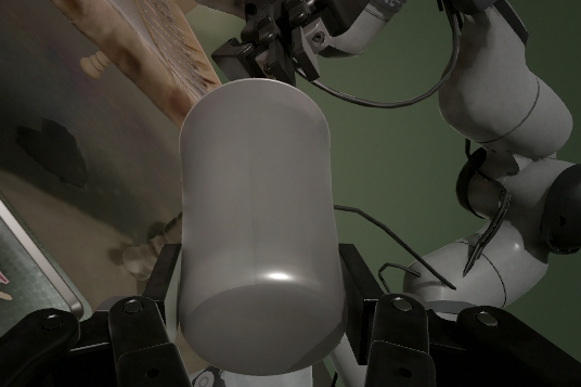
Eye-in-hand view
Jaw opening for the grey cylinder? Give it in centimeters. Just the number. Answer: 5.4
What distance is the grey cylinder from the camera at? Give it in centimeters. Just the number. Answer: 11.2
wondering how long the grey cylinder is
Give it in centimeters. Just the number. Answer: 12.0
